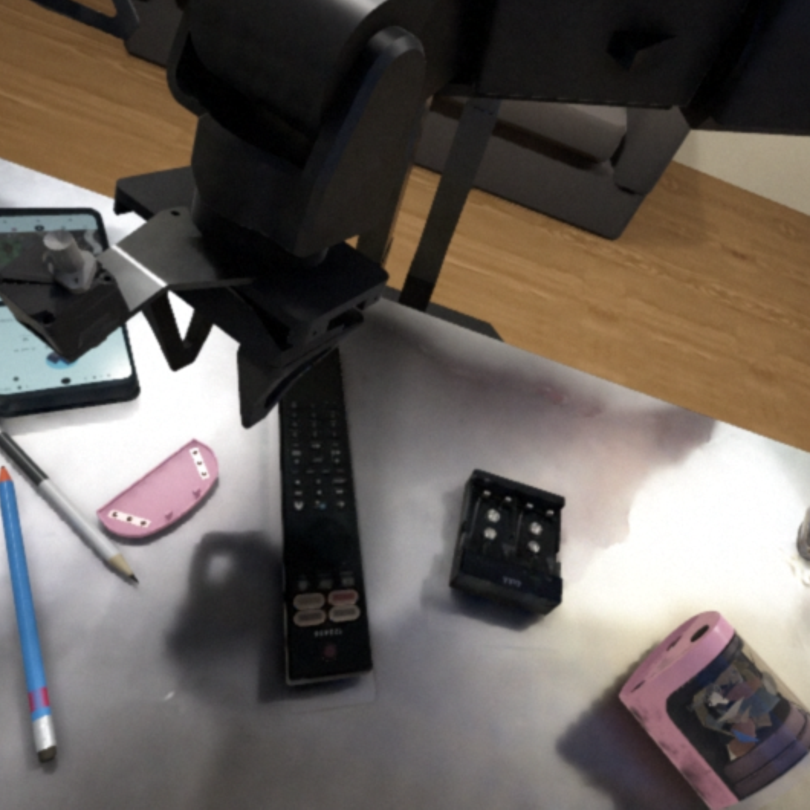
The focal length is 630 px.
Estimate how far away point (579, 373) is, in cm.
54.5
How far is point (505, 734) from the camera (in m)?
0.35
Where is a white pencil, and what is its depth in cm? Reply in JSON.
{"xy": [71, 514], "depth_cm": 34.5}
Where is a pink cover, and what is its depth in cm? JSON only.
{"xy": [182, 471], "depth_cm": 38.3}
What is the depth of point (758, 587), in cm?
46.1
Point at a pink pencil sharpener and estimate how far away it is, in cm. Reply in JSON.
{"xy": [717, 633], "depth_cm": 33.8}
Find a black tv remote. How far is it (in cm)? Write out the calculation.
Position in the image: (317, 497)
Edge pixels: (281, 519), (356, 511)
Size in the image = sqrt((356 - 281)**2 + (519 - 511)**2) = 75 px
Real size ~ 4.4 cm
Depth = focal length * real size / size in the image = 630 * 4.4 / 75 = 37.0 cm
